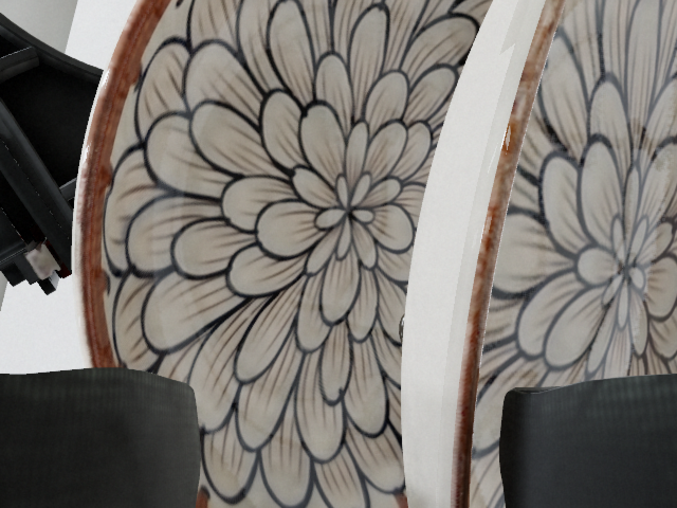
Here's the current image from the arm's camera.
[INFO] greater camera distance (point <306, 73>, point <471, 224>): point <306, 73>
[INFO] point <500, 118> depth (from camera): 7.3 cm
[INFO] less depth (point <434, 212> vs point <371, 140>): point <434, 212>
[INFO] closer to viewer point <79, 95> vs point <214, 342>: point <214, 342>
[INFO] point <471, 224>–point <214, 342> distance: 14.0 cm
